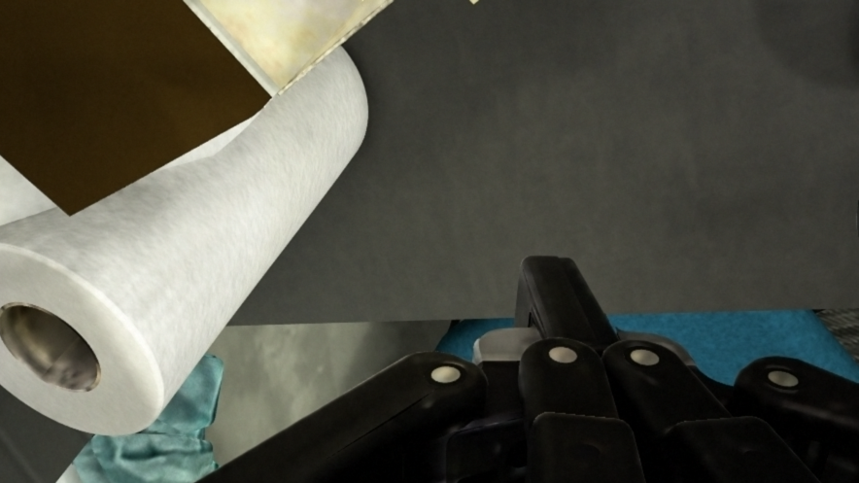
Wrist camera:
The gripper should point straight at pixel column 632, row 28. How far must it move in each in-plane direction?
(A) right: 0.079 m, then up: 0.017 m
(B) left: 0.079 m, then up: 0.017 m
A
Work out how far left or right pixel column 270, row 307 is from the claw.
(A) left: 0.099 m
(B) right: 0.099 m
A
Q: lateral offset of pixel column 292, row 219 from the end effector's fingertips.
(A) left: 0.069 m
(B) right: 0.069 m
A
